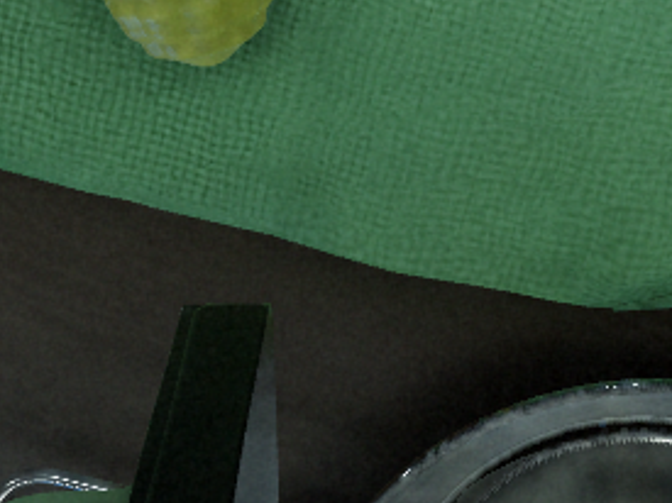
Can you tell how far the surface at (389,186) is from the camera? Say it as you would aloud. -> three hundred fifty-four millimetres
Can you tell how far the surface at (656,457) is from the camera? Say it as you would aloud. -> three hundred eighty-three millimetres
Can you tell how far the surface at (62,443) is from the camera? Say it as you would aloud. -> three hundred eighty-seven millimetres
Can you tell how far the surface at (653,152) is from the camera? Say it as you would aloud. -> three hundred fifty-one millimetres
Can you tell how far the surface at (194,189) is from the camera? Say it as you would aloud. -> three hundred fifty-nine millimetres
